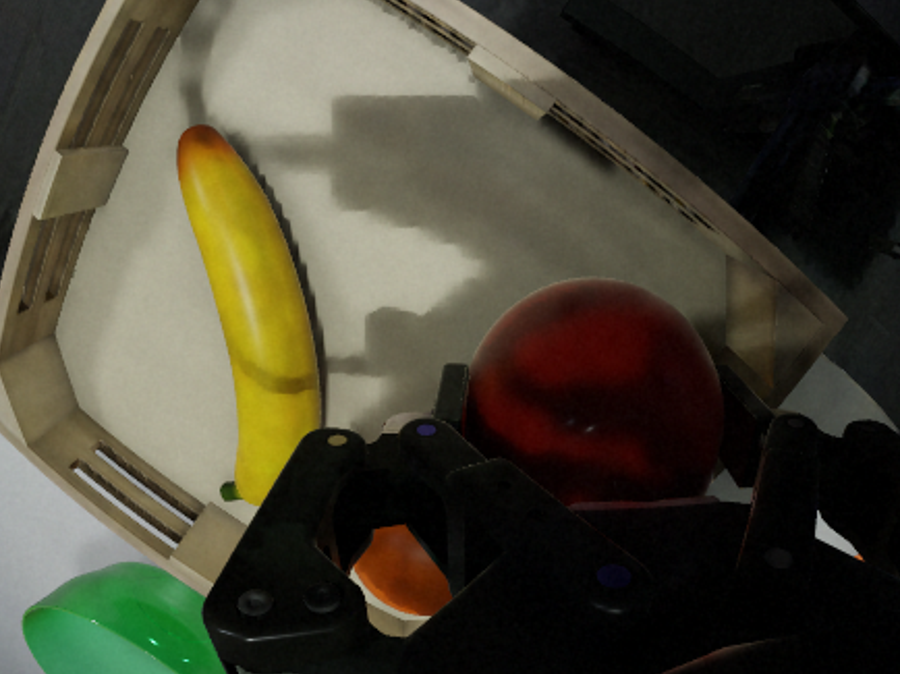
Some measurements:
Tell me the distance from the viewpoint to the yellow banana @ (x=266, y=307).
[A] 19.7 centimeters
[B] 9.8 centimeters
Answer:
[A] 19.7 centimeters
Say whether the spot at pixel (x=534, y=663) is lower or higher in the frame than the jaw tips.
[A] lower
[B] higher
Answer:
[A] lower
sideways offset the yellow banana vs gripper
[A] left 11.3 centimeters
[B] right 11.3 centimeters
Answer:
[A] left 11.3 centimeters
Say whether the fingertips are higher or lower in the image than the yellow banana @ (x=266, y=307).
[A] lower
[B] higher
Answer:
[A] lower
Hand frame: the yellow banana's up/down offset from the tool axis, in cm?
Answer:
up 1.4 centimeters
